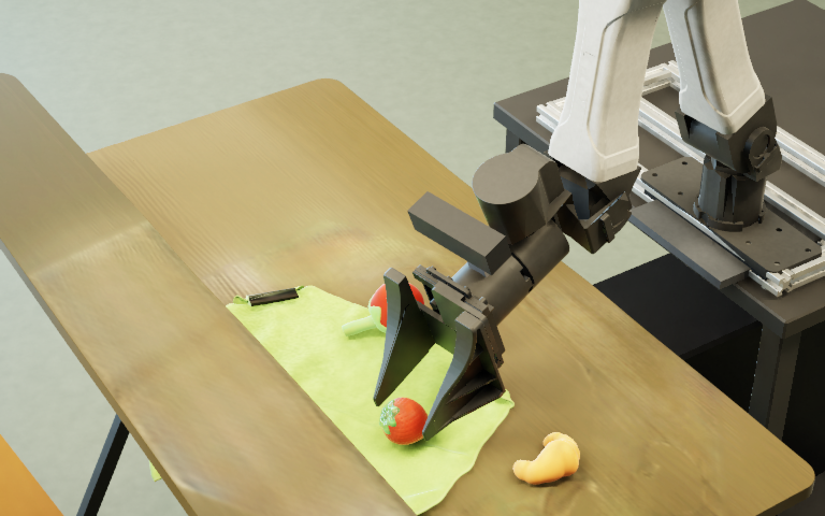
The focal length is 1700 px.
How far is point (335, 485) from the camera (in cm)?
124.6
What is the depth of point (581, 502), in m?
1.415
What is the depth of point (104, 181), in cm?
156.7
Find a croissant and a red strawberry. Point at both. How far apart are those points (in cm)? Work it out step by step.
Croissant: pixel (556, 452), depth ≈ 142.5 cm
Red strawberry: pixel (406, 414), depth ≈ 144.2 cm
Offset in the image plane ≈ 13.0 cm
Depth offset = 144.2 − 142.5 = 1.7 cm
Total distance = √(offset in the image plane² + depth offset²) = √(13.0² + 1.7²) = 13.1 cm
